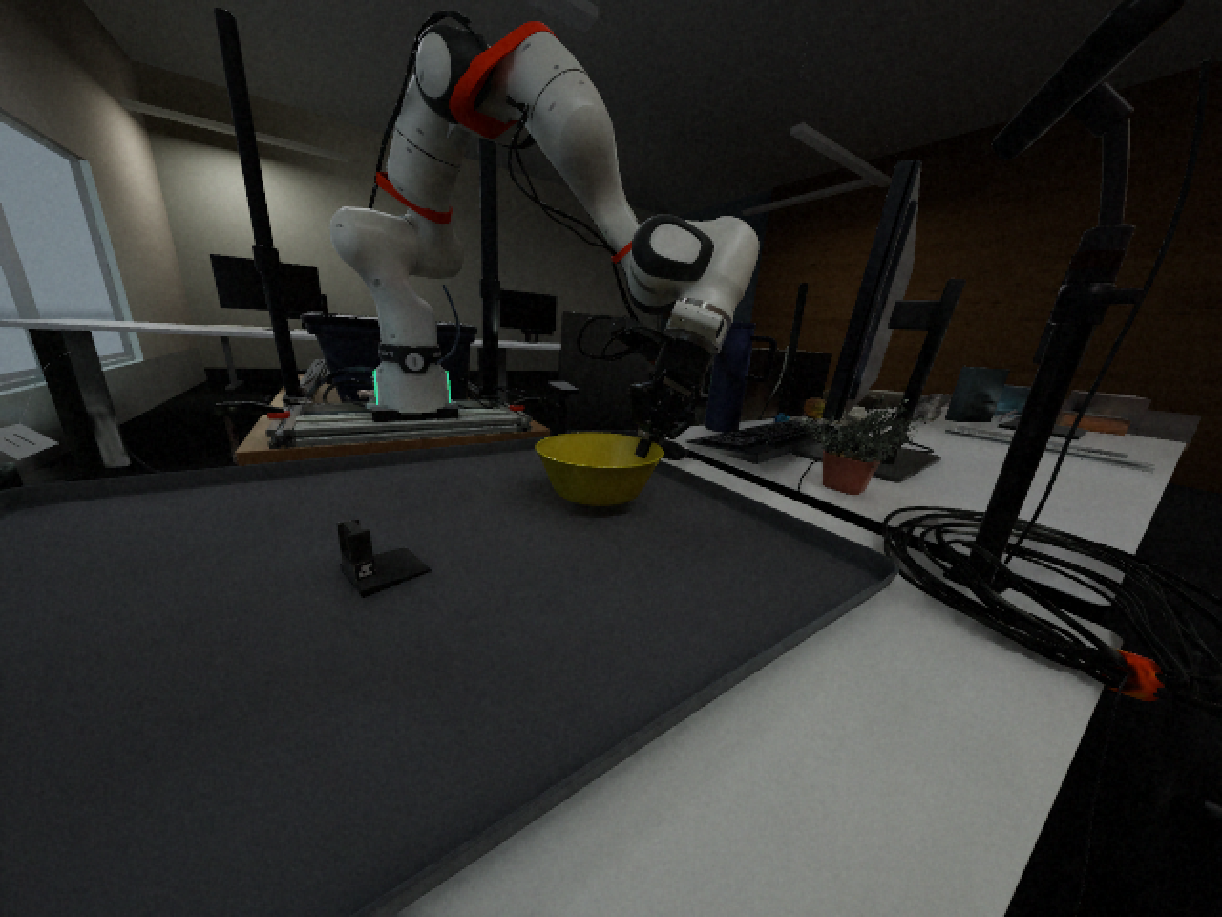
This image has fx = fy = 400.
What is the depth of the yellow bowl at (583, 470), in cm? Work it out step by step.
True size ~ 14.0 cm
Edges: (546, 469), (654, 469)
Size in pixels = 654 - 546 = 108 px
Depth = focal length * true size / size in pixels = 400 * 14.0 / 108 = 51.9 cm
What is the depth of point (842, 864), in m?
0.194
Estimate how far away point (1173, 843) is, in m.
0.869
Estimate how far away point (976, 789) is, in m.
0.231
